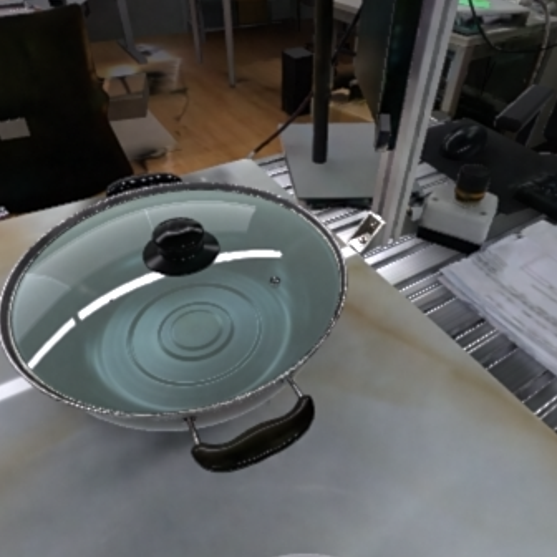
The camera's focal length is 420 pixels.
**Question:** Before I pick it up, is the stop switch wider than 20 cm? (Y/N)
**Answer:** N

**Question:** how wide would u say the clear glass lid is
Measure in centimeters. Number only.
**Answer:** 25.6

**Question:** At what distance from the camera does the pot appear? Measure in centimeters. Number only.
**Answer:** 24.2

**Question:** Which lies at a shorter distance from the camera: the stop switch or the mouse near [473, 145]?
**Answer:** stop switch

